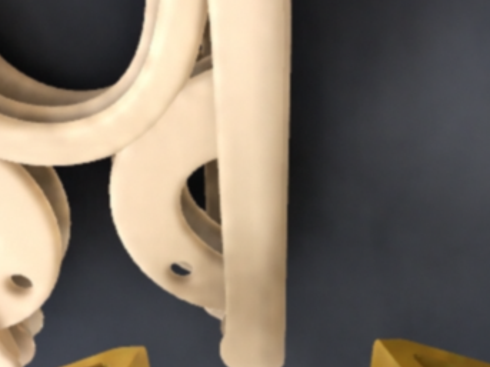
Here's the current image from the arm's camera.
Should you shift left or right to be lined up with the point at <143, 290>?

left

